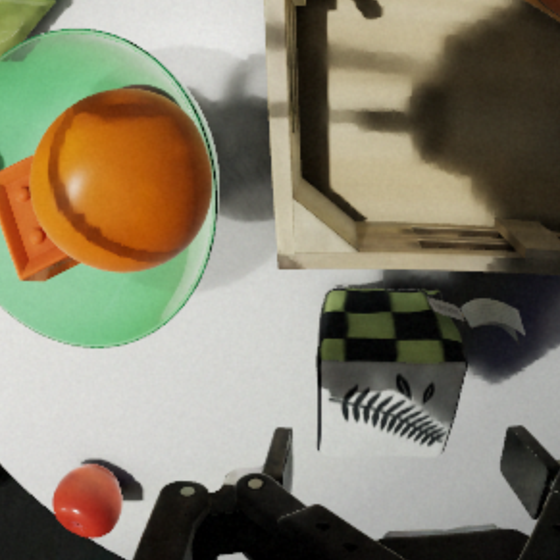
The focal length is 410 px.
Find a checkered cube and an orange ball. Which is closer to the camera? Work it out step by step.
Checkered cube: pixel (412, 364), depth ≈ 19.5 cm
Orange ball: pixel (87, 199), depth ≈ 10.7 cm
Compare the depths: 10.7 < 19.5
Answer: orange ball
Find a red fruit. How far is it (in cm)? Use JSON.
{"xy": [76, 505], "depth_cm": 32.9}
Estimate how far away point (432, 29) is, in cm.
16.4
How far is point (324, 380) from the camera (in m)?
0.202
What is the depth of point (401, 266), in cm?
19.3
